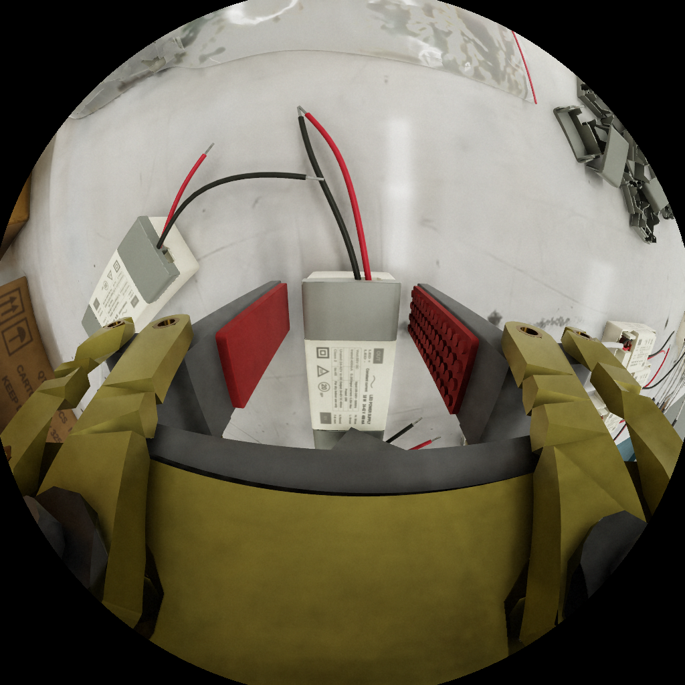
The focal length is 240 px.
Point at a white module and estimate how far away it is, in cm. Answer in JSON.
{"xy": [342, 384], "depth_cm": 11.3}
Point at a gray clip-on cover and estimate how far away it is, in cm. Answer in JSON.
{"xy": [371, 307], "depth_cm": 9.5}
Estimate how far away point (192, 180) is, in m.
0.096
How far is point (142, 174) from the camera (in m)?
0.090
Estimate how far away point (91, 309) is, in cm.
9.9
